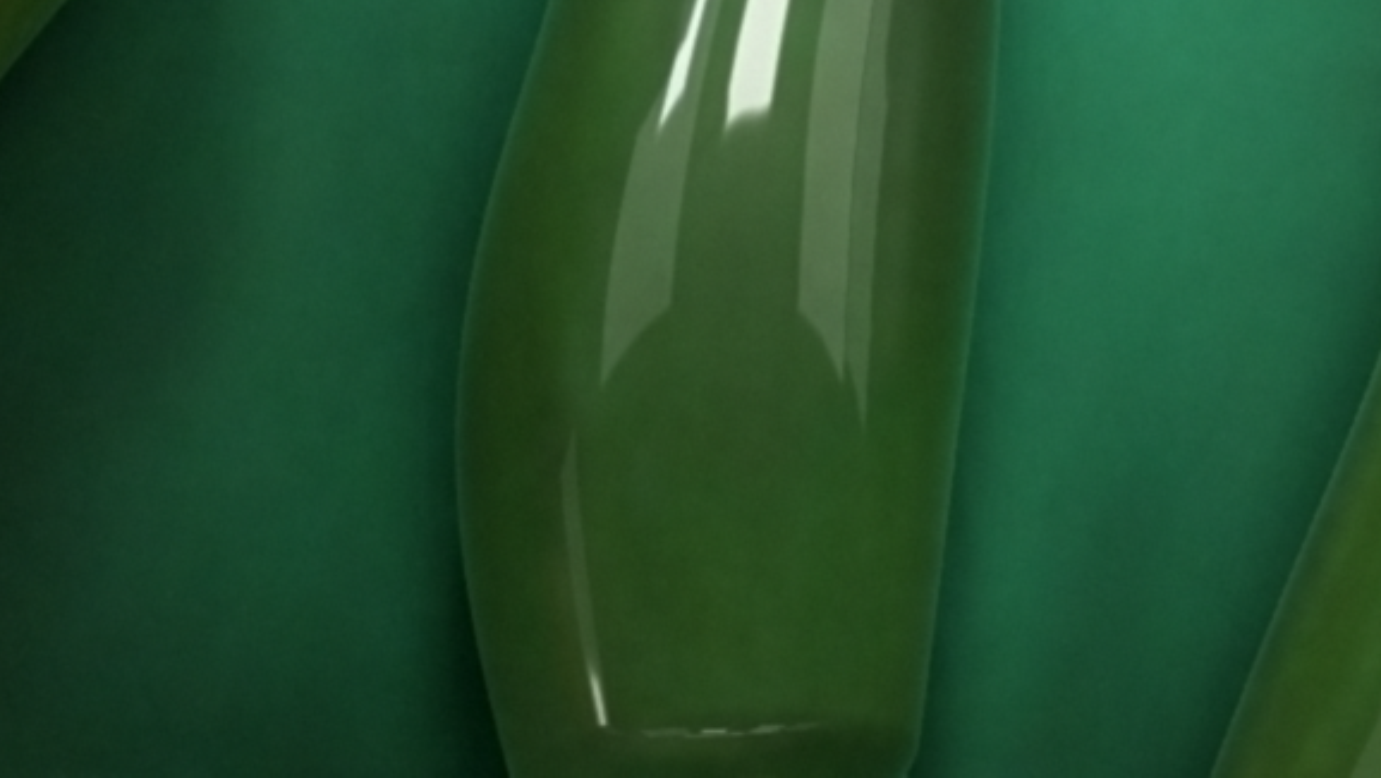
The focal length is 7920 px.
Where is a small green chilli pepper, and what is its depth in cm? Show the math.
Position in the image: (774, 56)
Edge pixels: (529, 65), (992, 117)
Apparent span = √((992 − 529)² + (117 − 65)²) = 466 px
True span ≈ 2.9 cm
Depth = focal length × true span / apparent span = 7920 × 2.9 / 466 = 49.3 cm
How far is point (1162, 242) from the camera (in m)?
0.52
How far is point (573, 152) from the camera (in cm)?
48.7
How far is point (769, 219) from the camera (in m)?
0.48
